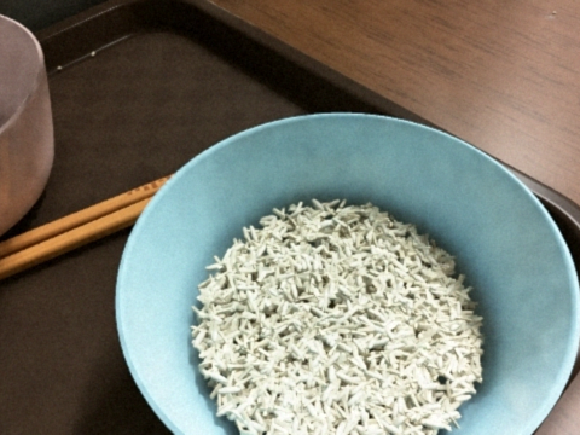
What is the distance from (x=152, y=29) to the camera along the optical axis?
1.054 ft

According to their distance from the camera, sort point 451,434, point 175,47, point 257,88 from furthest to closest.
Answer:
1. point 175,47
2. point 257,88
3. point 451,434

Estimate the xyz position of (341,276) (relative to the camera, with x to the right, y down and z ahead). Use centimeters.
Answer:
(1.7, 1.9, 18.2)

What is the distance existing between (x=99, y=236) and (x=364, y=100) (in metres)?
0.127

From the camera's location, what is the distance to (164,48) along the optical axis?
1.016 feet

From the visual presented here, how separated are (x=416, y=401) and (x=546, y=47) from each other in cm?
23.2

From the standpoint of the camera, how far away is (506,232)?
0.550 ft

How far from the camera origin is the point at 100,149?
0.258 m

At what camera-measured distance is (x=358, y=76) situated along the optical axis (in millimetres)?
293

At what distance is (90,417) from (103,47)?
0.211 meters

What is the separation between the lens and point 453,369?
0.534 ft

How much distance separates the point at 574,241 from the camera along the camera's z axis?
0.195 meters

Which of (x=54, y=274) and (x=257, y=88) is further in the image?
(x=257, y=88)

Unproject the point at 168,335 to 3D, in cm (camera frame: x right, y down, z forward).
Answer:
(-3.5, 3.4, 16.2)

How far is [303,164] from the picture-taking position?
0.194 m

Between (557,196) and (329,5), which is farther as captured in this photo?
(329,5)

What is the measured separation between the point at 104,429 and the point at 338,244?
9.5cm
